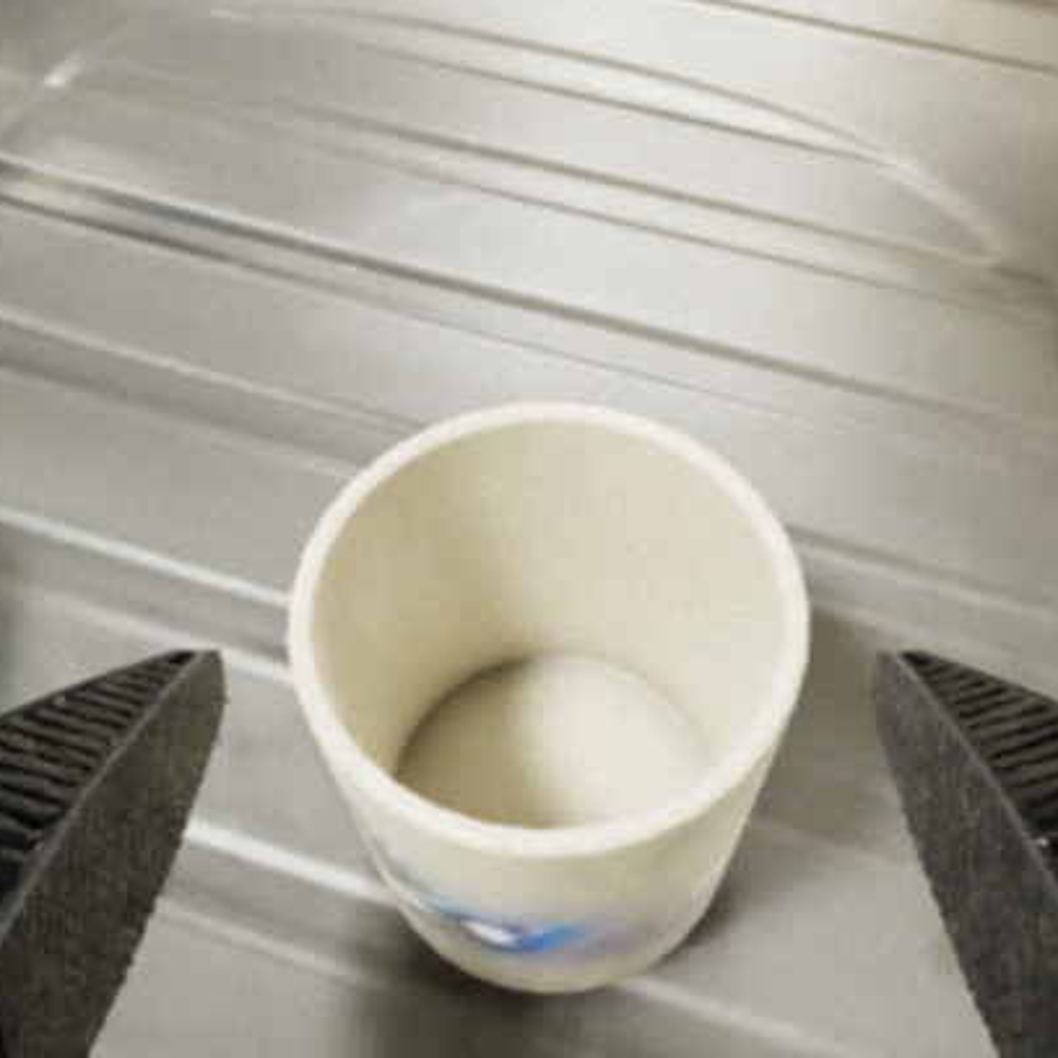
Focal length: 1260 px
Is the width of the painted cup seen at [549, 658] above 1.8 inches? True or false?
=> true
please estimate depth for the painted cup seen at [549, 658]
(in inches) A rough figure will do.
=> ~11 inches
